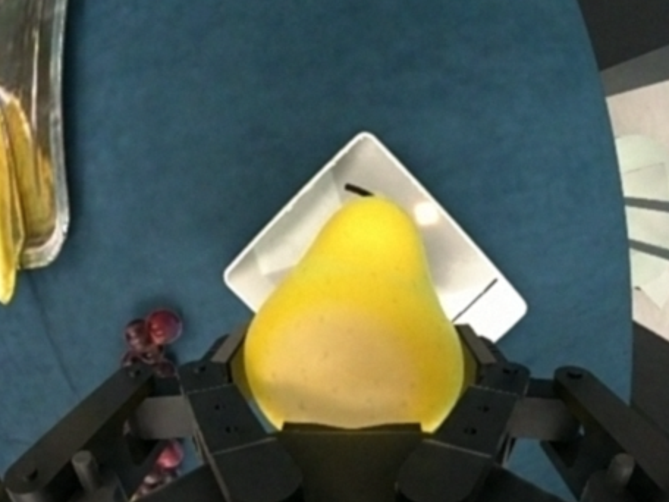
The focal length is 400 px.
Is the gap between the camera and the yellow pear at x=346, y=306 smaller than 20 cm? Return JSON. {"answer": true}
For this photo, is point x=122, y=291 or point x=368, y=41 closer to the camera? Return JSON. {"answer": "point x=368, y=41"}
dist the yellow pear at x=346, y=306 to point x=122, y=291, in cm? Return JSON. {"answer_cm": 17.5}
